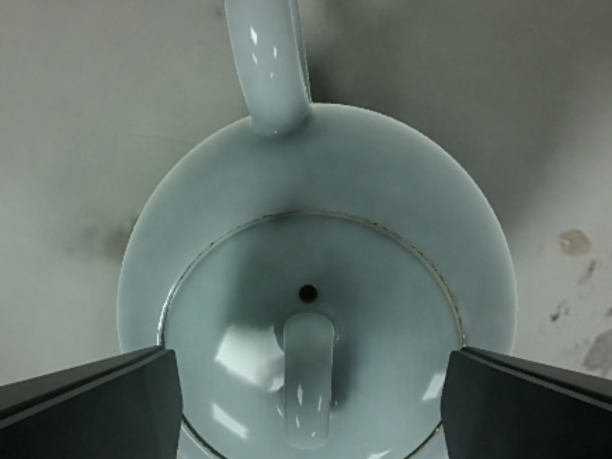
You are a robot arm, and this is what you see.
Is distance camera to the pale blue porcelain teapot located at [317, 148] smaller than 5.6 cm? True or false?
false
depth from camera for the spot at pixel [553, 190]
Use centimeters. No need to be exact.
approximately 18 cm
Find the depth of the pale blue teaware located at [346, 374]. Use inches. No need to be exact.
approximately 4 in
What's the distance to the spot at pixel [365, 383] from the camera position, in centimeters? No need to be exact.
approximately 11 cm
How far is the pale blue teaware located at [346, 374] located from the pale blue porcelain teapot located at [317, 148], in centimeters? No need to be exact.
approximately 3 cm
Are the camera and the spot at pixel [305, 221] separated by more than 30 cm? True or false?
false
